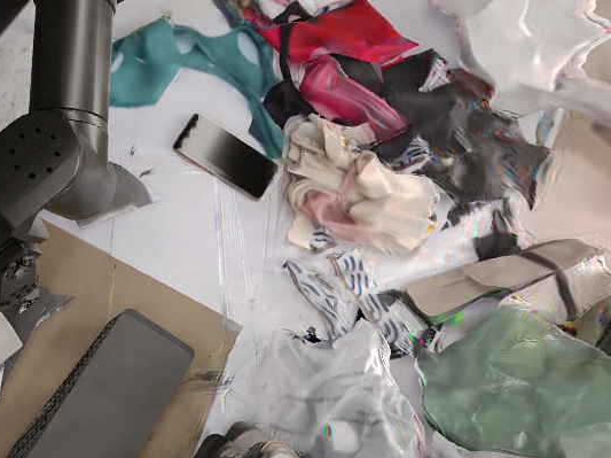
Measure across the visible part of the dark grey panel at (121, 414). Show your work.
Real size ≈ 11.3 cm
Endpoints: (75, 384), (150, 433)
Apparent size = √((150 - 75)² + (433 - 384)²) = 90 px
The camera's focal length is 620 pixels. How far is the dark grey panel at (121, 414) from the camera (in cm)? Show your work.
Depth = focal length × real size / apparent size = 620 × 11.3 / 90 = 77.8 cm
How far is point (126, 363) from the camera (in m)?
0.806
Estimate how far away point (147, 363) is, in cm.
81.4
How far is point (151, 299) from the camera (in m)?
0.899
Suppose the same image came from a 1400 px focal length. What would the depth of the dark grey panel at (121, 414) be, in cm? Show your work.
Depth = focal length × real size / apparent size = 1400 × 11.3 / 90 = 175.8 cm
